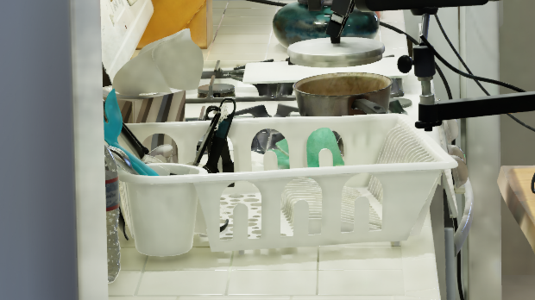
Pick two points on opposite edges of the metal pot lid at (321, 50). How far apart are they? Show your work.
True span ≈ 15.4 cm
Opposite edges: (287, 53), (384, 46)
Span in pixels = √((384 − 287)² + (53 − 46)²) = 97 px
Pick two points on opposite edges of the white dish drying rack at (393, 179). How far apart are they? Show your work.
True span ≈ 41.6 cm
Opposite edges: (120, 192), (440, 177)
Span in pixels = √((440 − 120)² + (192 − 177)²) = 320 px
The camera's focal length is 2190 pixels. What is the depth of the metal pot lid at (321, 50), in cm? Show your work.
Depth = focal length × true span ÷ span in pixels = 2190 × 15.4 ÷ 97 = 347.7 cm
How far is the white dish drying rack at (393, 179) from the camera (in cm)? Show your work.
Depth = focal length × true span ÷ span in pixels = 2190 × 41.6 ÷ 320 = 284.7 cm
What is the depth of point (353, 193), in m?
3.094
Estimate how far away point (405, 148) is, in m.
3.016
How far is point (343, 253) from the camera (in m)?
2.857
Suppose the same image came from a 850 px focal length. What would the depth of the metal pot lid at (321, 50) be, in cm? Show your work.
Depth = focal length × true span ÷ span in pixels = 850 × 15.4 ÷ 97 = 134.9 cm
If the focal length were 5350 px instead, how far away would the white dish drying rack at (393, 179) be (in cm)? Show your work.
Depth = focal length × true span ÷ span in pixels = 5350 × 41.6 ÷ 320 = 695.5 cm
